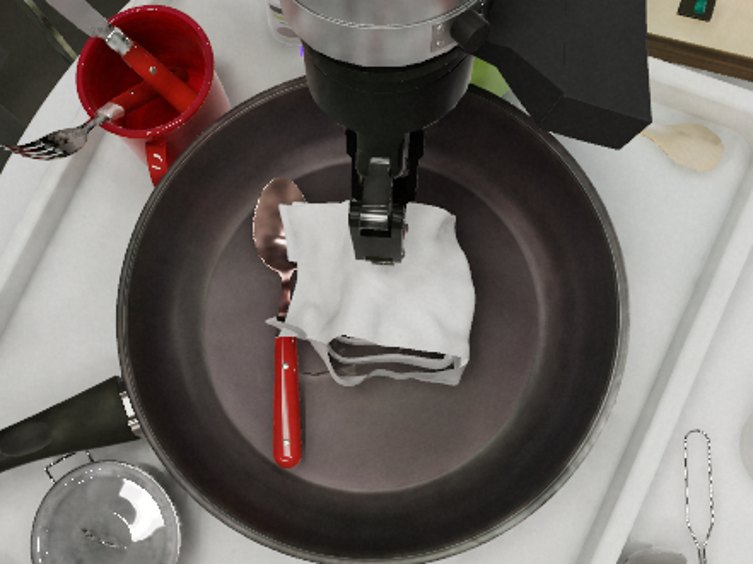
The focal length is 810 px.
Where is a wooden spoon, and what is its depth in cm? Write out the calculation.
Pixel: (695, 137)
Edges: (664, 124), (716, 164)
Size in pixels = √((716 − 664)² + (164 − 124)²) = 66 px
Actual size ≈ 4.2 cm
Depth = focal length × actual size / size in pixels = 810 × 4.2 / 66 = 51.5 cm
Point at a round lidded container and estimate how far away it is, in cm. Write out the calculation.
Pixel: (86, 549)
Edges: (30, 540), (180, 540)
Size in pixels = 180 − 30 = 150 px
Actual size ≈ 9.9 cm
Depth = focal length × actual size / size in pixels = 810 × 9.9 / 150 = 53.5 cm
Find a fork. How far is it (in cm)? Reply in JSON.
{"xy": [115, 110], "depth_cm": 52.2}
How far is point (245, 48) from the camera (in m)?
0.59
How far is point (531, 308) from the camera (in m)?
0.53
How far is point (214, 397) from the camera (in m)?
0.55
